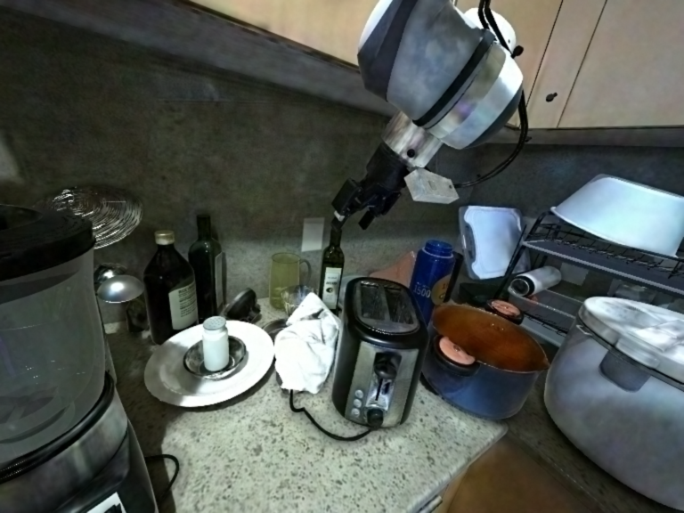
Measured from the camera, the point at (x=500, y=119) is 262mm away.
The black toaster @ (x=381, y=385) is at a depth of 410mm.
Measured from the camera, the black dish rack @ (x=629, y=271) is 681mm away.
